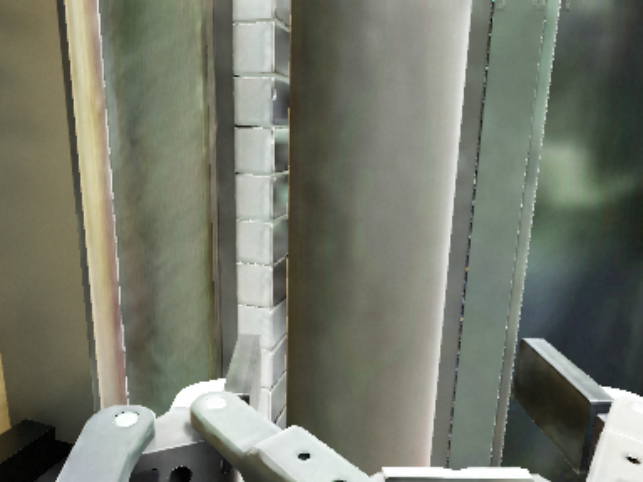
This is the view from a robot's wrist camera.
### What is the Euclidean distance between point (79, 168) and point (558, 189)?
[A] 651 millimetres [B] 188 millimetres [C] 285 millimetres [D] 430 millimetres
[D]

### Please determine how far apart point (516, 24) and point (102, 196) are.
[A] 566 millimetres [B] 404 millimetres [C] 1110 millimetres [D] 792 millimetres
[B]

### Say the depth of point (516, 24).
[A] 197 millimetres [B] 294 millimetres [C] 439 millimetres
[C]

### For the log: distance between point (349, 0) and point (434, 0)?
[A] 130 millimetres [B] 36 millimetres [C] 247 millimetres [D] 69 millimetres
[B]

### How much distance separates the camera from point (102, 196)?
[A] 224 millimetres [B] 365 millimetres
[A]

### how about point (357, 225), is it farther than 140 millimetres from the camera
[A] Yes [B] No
[A]

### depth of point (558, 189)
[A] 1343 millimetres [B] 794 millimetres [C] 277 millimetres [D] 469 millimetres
[D]

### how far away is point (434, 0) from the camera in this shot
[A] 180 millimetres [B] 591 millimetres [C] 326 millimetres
[A]

